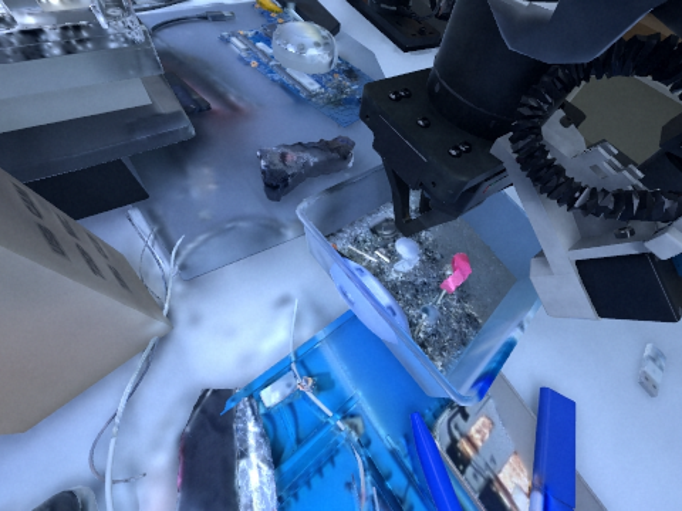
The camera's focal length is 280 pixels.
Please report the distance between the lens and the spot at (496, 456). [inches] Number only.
6.4
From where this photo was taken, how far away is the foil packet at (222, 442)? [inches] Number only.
6.4
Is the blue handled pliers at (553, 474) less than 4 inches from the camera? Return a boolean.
false
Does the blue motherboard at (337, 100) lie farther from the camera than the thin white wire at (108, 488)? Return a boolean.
true
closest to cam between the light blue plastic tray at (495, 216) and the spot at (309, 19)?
light blue plastic tray at (495, 216)
